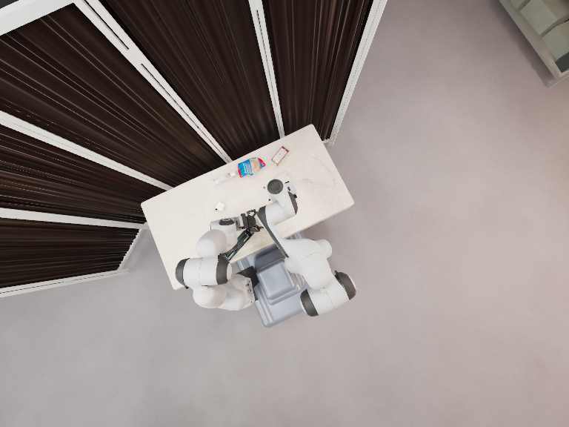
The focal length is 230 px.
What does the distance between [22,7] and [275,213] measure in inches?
35.99

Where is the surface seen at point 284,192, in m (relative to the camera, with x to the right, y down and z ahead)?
(-0.002, -0.088, 0.947)

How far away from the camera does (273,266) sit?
1.49 meters

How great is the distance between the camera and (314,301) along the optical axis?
2.724ft

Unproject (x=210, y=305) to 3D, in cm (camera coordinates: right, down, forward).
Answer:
(-30.5, 37.5, 93.4)

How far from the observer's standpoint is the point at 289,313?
5.962ft

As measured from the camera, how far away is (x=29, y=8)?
600mm

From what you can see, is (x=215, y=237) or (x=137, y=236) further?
(x=137, y=236)

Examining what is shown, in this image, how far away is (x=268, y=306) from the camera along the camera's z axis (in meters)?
1.83

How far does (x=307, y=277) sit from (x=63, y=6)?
1068mm

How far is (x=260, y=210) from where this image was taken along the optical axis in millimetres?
973

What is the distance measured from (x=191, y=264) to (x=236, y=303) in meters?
0.37

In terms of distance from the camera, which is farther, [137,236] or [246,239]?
[137,236]

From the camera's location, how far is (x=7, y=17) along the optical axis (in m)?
0.60

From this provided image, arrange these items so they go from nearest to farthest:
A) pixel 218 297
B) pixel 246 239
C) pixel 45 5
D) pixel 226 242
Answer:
pixel 45 5
pixel 218 297
pixel 226 242
pixel 246 239

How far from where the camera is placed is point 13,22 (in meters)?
0.61

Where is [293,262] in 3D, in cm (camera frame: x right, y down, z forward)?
(4.6, 24.1, 113.2)

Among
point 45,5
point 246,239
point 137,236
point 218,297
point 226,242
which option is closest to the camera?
point 45,5

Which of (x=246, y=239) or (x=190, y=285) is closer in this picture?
(x=190, y=285)

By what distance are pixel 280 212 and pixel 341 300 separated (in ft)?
1.35

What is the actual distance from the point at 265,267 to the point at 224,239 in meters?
0.54

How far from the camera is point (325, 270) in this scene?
31.57 inches

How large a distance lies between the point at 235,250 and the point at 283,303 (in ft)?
2.11
